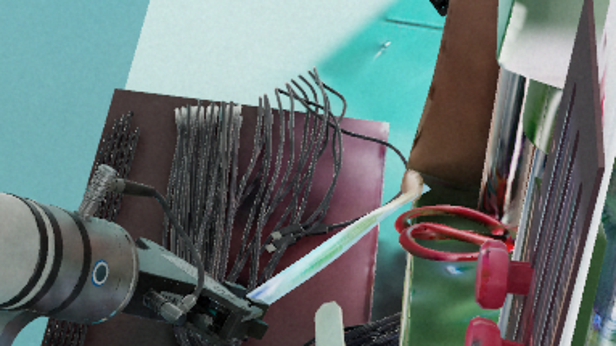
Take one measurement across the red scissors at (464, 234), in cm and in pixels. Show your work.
Actual size ~ 7.6 cm
Endpoints: (400, 234), (511, 234)
Apparent size = 511 - 400 = 111 px
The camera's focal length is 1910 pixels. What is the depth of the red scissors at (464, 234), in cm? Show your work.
Distance = focal length * actual size / apparent size = 1910 * 7.6 / 111 = 130.8 cm
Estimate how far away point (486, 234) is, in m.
1.271
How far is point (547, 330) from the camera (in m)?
0.756
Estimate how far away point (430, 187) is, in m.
1.317
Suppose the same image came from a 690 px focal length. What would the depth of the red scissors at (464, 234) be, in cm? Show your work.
Distance = focal length * actual size / apparent size = 690 * 7.6 / 111 = 47.2 cm
